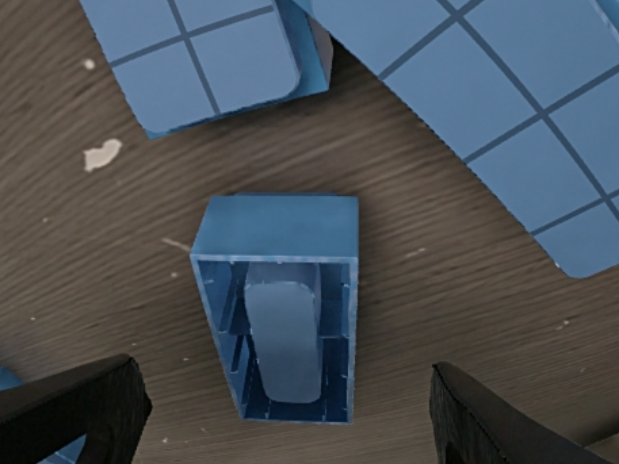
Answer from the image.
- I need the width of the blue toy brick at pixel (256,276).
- About 3.2 centimetres.
